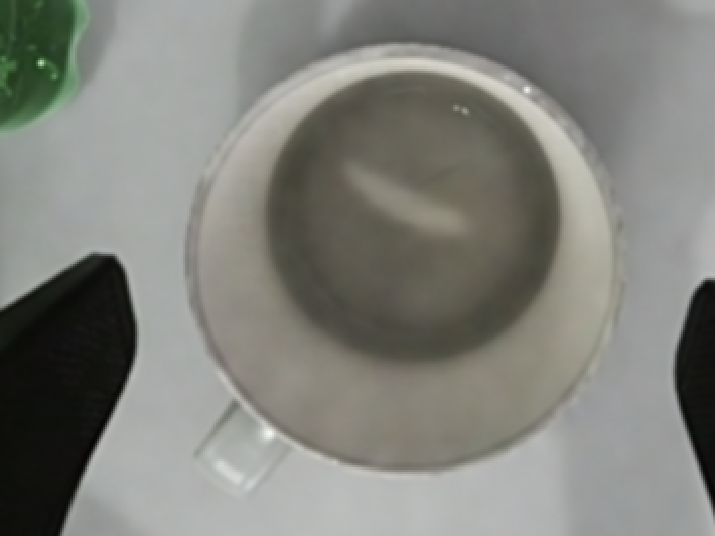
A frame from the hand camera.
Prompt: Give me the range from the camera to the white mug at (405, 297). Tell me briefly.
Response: Maybe 212 millimeters.

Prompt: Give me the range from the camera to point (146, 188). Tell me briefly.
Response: Maybe 220 millimeters.

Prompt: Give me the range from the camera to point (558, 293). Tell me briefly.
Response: Maybe 175 millimeters.

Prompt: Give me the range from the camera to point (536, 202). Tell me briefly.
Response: Maybe 201 millimeters.

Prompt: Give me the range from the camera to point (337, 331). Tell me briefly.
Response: Maybe 211 millimeters.

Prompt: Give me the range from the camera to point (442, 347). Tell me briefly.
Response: Maybe 210 millimeters.

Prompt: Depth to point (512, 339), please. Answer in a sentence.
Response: The depth is 188 millimeters.

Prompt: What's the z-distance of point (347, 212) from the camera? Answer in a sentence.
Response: Its depth is about 209 millimeters.

